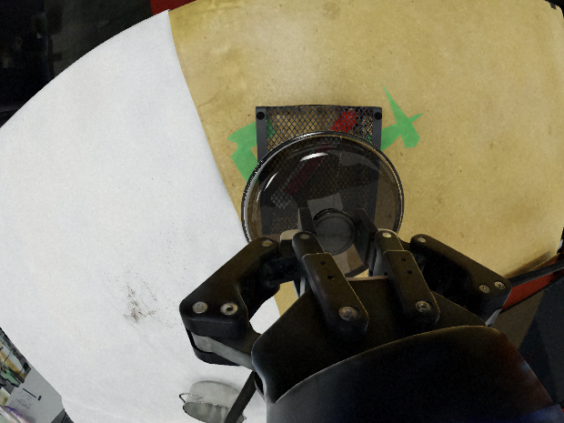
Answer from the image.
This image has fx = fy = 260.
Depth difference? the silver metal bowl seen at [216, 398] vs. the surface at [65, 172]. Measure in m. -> My estimate is 0.114 m.
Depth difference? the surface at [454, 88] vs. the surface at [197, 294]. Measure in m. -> My estimate is 0.142 m.
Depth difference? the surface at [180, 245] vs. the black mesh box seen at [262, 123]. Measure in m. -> My estimate is 0.111 m.
